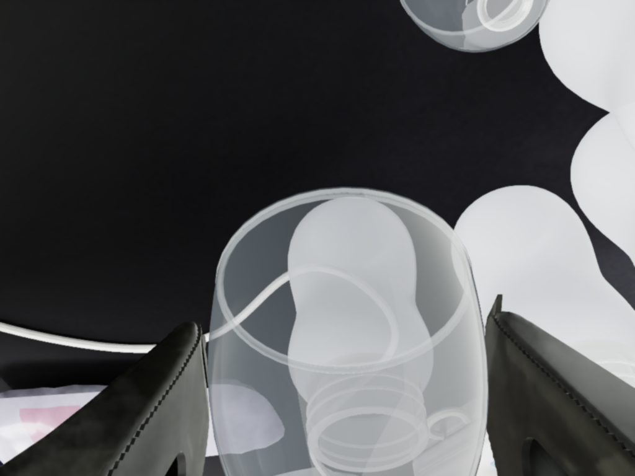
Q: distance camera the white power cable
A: The white power cable has a depth from the camera of 276 mm.
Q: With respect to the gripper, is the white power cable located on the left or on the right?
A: Measured against the claw, the white power cable lies left.
